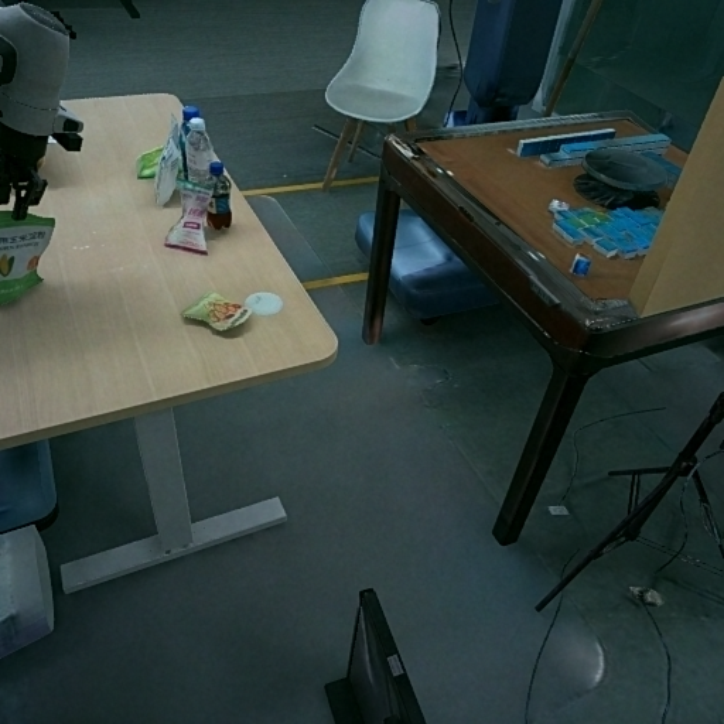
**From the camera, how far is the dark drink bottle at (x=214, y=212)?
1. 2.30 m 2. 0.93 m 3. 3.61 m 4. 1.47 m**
4.

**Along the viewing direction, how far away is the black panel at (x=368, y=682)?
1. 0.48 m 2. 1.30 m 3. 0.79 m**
2.

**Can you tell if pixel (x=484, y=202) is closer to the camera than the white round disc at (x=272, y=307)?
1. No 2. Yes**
1.

